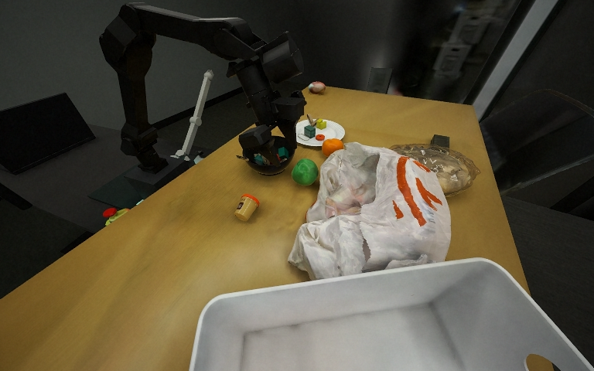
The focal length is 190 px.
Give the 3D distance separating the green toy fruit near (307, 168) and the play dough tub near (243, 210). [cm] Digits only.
20.6
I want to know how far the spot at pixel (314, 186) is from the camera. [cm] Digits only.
58.7
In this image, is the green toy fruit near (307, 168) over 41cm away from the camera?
Yes.
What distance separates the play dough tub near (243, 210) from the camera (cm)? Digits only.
47.8
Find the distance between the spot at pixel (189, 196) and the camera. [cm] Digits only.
57.1
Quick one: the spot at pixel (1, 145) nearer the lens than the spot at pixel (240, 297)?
No.
